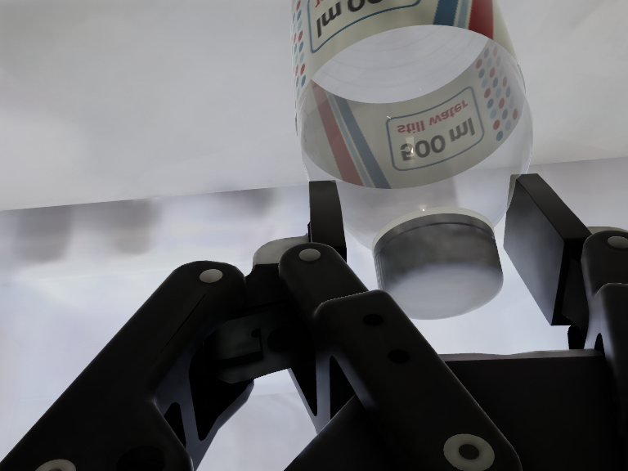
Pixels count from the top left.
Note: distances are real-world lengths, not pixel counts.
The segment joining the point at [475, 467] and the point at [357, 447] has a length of 1.7 cm.
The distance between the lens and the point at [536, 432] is 8.3 cm.
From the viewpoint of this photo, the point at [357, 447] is 8.2 cm away.
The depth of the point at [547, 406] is 8.8 cm.
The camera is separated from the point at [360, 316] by 9.7 cm.
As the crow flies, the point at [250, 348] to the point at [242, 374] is 0.6 cm.
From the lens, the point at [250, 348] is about 11.8 cm away.
